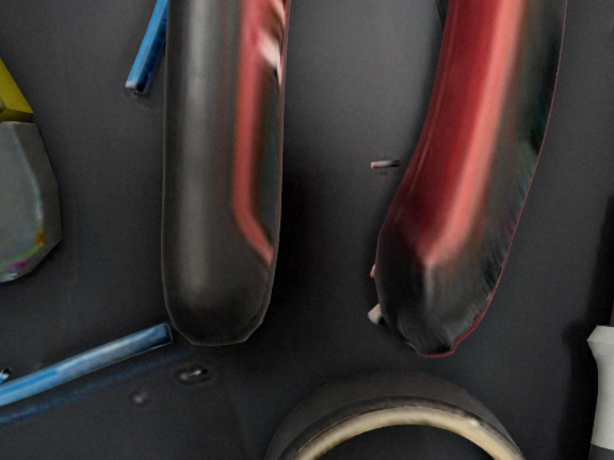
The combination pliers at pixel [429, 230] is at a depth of 13 cm.
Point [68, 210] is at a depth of 15 cm.
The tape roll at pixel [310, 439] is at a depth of 14 cm.
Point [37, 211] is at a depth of 14 cm.
